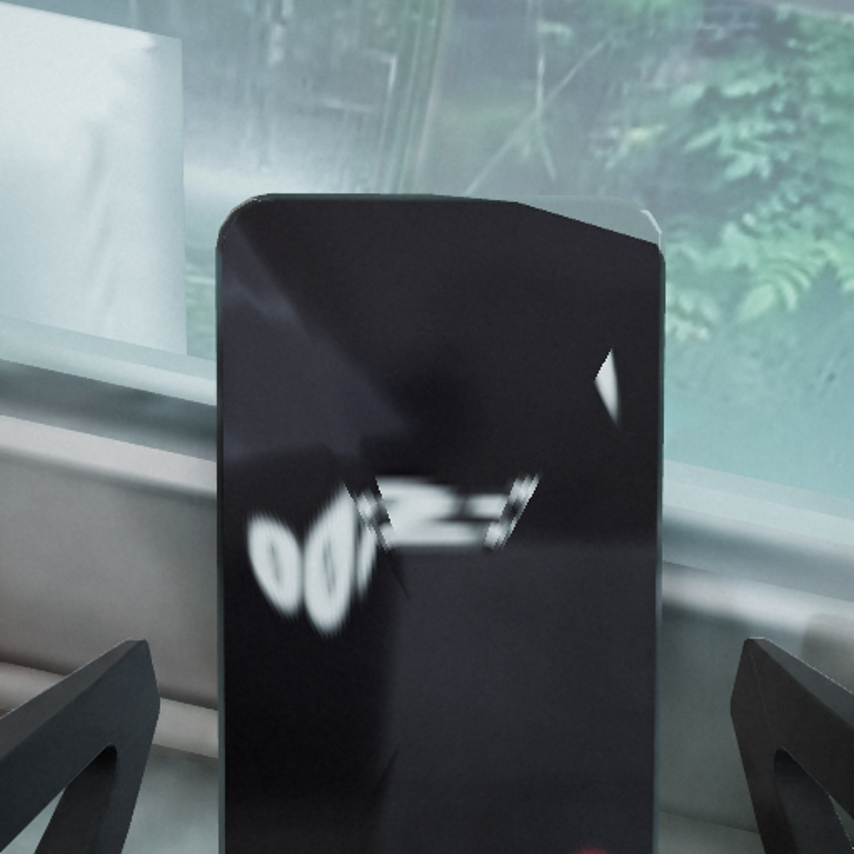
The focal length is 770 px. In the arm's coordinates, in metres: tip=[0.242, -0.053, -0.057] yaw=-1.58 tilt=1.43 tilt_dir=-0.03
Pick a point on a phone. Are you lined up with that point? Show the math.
Phone: at (507, 519)
Where the gripper would land if lowered straight down: (422, 736)
Gap right in the image ≈ 0.008 m
Gap up in the image ≈ 0.019 m
Image right, in the arm's axes = (cos(yaw), sin(yaw)) = (cos(-1.58), sin(-1.58)) = (-0.009, -1.000)
Image up, in the arm's axes = (-sin(yaw), cos(yaw)) = (1.000, -0.009)
Move = gap right * image right + gap up * image up = 0.008 * (-0.009, -1.000) + 0.019 * (1.000, -0.009) = (0.019, -0.008) m
New position = tip + move = (0.242, -0.053) + (0.019, -0.008) = (0.261, -0.061) m
Distance to move = sqrt(0.019^2 + (-0.008)^2) = 0.021 m
Lined up (within 0.02 m)? 0.021 >= 0.02, so no
